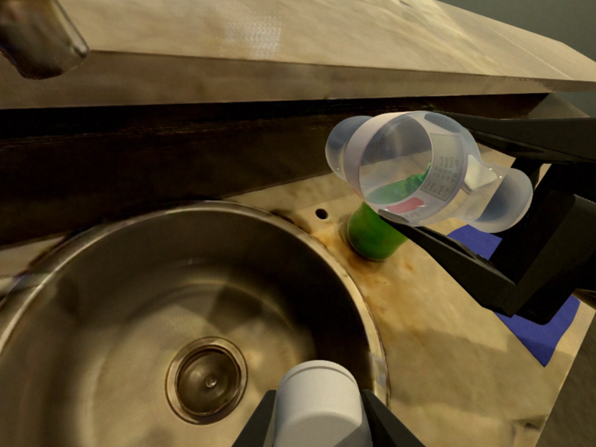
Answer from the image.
> Q: distance between the point at (511, 262) and the sink drain strainer at (203, 378)? Tell me briefly.
Roughly 401 millimetres.
> From where the camera is, is the sink drain strainer at (203, 378) the more distant one compared to the clear plastic bottle at (412, 180)? (yes/no)
yes
> Is the gap between the camera and the point at (202, 294) smaller than 1000 millimetres? (yes/no)
yes
> Next, the distance between the point at (154, 405) and the clear plastic bottle at (412, 180). Tell me briefly.
About 422 millimetres.
